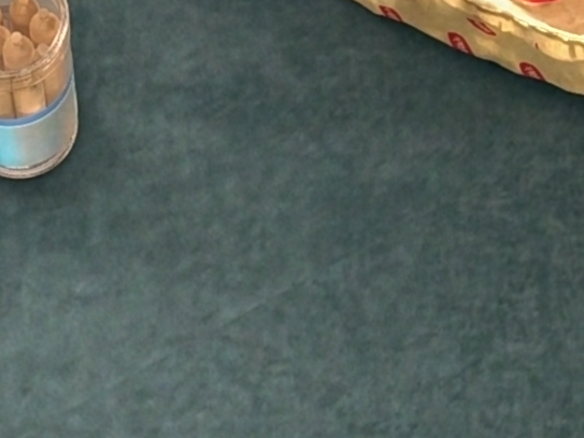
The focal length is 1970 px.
> Estimate the real-world distance between the surface at <12, 299> and the surface at <425, 263>. (in millimetres)
186
> Tell me the distance between the surface at <321, 282> and the surface at <274, 246>. (in millimetres)
27
> So how far is the surface at <47, 287> from the surface at <84, 220>? (in millimetres)
36
